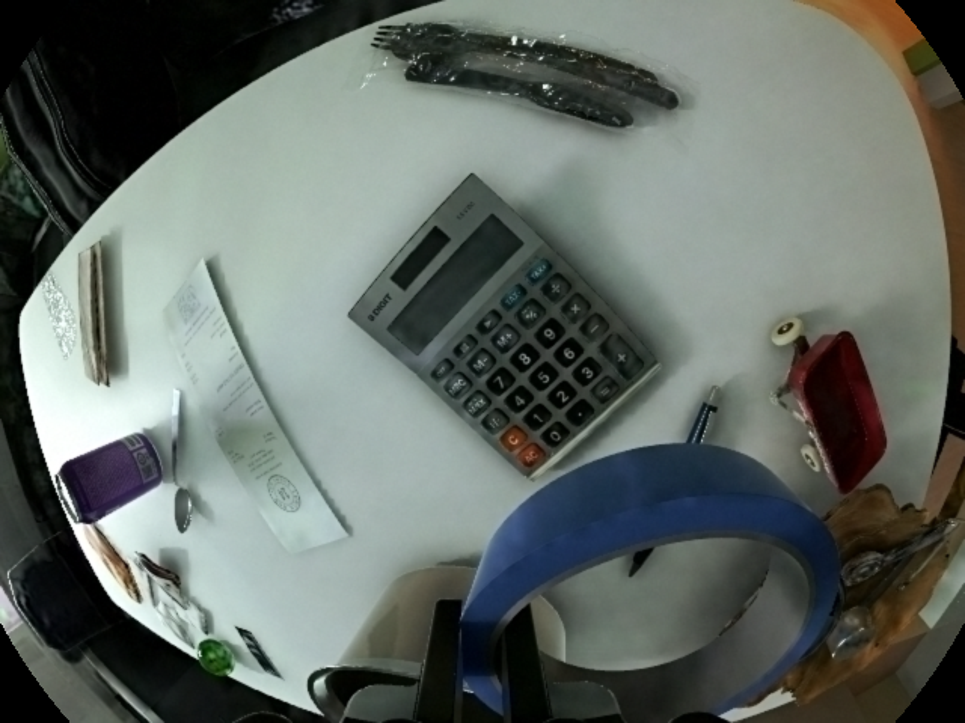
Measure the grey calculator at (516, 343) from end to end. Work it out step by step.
True size ≈ 13.9 cm
Endpoints: (407, 241), (602, 423)
Apparent size = sqrt((602 - 407)^2 + (423 - 241)^2) = 267 px
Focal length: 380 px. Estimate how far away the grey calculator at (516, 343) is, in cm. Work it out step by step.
Depth = focal length * true size / apparent size = 380 * 13.9 / 267 = 19.8 cm
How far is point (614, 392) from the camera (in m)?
0.189
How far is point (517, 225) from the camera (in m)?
0.177
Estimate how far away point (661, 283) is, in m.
0.188
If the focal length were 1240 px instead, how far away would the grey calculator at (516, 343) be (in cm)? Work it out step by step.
Depth = focal length * true size / apparent size = 1240 * 13.9 / 267 = 64.6 cm
